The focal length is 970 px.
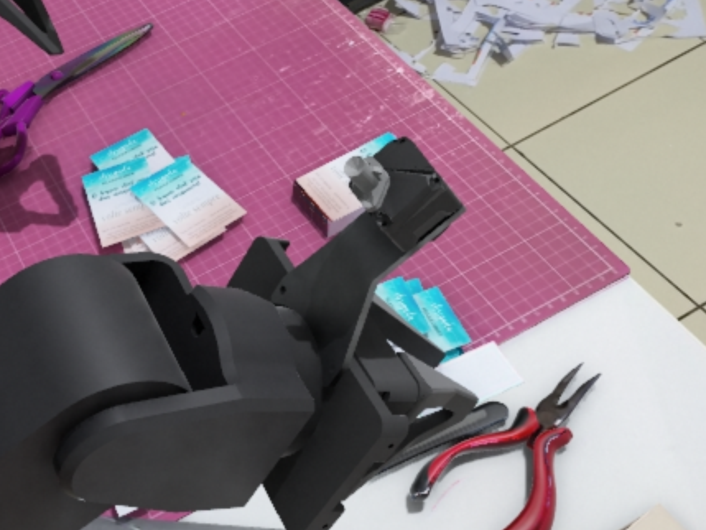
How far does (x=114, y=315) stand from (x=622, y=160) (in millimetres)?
1600

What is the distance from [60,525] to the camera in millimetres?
310

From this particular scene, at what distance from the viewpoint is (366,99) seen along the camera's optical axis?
771 mm

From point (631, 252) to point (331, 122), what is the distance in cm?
101.1

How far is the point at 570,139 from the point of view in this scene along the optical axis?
6.013 feet

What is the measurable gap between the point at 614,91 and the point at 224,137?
1.312 meters

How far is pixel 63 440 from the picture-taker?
0.279 meters

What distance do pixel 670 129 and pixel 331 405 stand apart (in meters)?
1.619

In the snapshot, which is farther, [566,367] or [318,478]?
[566,367]

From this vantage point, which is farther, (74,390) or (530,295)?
(530,295)

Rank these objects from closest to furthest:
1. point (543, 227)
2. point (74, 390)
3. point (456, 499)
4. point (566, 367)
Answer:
1. point (74, 390)
2. point (456, 499)
3. point (566, 367)
4. point (543, 227)

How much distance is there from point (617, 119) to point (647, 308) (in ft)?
4.276

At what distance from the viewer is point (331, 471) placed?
34.0 centimetres

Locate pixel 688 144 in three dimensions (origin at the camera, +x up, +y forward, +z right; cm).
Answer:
(21.3, 179.9, 59.2)

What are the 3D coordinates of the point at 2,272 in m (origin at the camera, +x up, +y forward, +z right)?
(-0.005, 0.684, -0.252)

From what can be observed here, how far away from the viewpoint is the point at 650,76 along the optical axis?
6.314 feet

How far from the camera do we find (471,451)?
55.8cm

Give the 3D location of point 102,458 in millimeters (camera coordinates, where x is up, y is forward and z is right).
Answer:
(-57, 280, -74)

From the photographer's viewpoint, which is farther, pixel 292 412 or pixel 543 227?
pixel 543 227

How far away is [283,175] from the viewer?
2.375ft

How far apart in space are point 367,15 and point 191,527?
168.6 centimetres

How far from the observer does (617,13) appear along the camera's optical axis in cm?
205.7

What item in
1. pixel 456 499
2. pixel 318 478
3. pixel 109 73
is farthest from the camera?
pixel 109 73
